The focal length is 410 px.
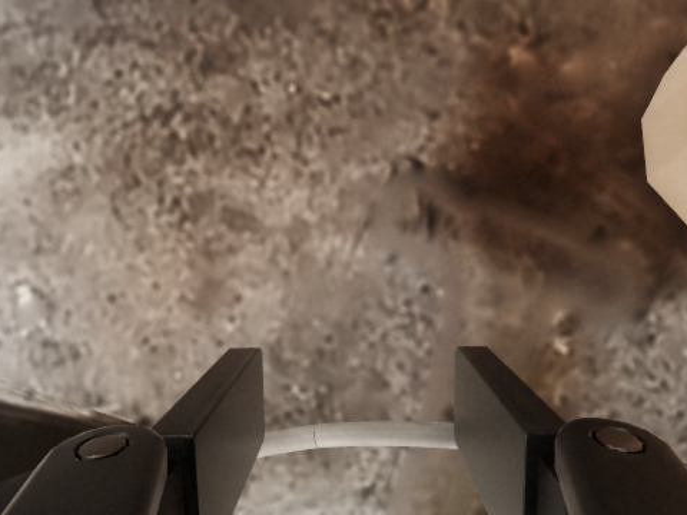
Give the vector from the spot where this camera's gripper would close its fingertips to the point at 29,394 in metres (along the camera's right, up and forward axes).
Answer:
(-0.113, -0.019, 0.056)

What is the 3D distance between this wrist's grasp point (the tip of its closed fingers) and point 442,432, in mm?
33

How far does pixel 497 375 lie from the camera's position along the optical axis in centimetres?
7.1

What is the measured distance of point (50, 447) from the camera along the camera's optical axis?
145 mm

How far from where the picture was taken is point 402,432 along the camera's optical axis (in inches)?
4.40

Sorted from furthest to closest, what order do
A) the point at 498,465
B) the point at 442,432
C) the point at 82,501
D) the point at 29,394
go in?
the point at 29,394, the point at 442,432, the point at 498,465, the point at 82,501

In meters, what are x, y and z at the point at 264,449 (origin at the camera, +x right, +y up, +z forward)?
(-0.023, -0.057, 0.123)

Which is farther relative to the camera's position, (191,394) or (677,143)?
(677,143)

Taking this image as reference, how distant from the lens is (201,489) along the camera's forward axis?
56 millimetres

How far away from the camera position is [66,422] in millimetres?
145

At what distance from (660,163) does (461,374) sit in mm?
105

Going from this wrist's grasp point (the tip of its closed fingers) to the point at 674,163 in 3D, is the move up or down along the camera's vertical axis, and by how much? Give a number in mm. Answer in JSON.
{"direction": "up", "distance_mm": 57}

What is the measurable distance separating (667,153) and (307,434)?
13.8 centimetres

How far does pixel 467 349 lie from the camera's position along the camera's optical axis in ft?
0.280

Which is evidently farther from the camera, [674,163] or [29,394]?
[29,394]

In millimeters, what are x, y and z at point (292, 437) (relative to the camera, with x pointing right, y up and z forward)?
(-14, -52, 121)

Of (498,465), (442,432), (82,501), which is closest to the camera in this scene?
(82,501)

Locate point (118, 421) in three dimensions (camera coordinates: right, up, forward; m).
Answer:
(-0.079, -0.058, 0.149)

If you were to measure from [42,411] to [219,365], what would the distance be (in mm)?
107

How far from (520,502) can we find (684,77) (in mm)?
132

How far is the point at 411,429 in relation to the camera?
11.2 centimetres

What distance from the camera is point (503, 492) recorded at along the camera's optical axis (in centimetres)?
6.1

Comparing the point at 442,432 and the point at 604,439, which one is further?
the point at 442,432

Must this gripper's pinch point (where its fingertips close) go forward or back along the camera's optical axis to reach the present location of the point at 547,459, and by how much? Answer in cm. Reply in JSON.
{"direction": "back", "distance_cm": 4.2}

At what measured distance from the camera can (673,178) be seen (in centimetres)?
12.8
